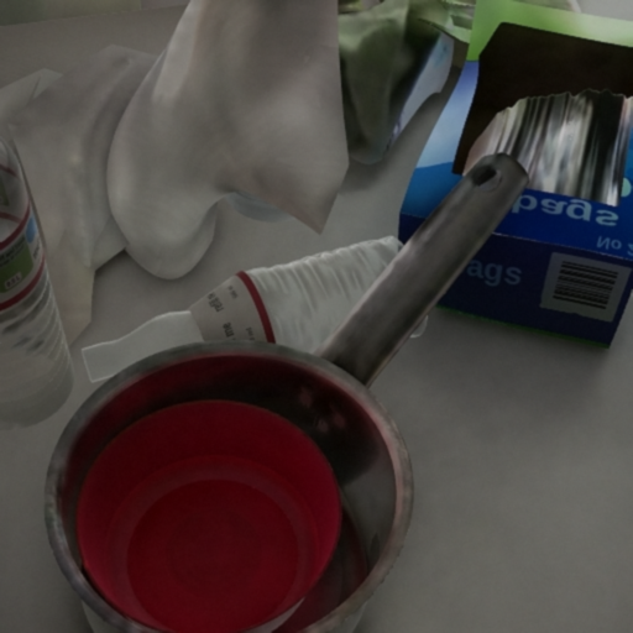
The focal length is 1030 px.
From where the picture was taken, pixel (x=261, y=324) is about 52.2 centimeters away.
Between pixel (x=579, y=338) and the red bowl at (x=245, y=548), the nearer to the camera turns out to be the red bowl at (x=245, y=548).
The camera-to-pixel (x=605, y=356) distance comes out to 59.0 centimeters.
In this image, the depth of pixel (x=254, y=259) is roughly 62.6 centimeters.
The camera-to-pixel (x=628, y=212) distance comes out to 55.0 centimeters.
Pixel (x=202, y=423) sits 51.0 centimeters from the camera.
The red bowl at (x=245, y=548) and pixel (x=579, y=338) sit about 23.0 centimeters from each other.
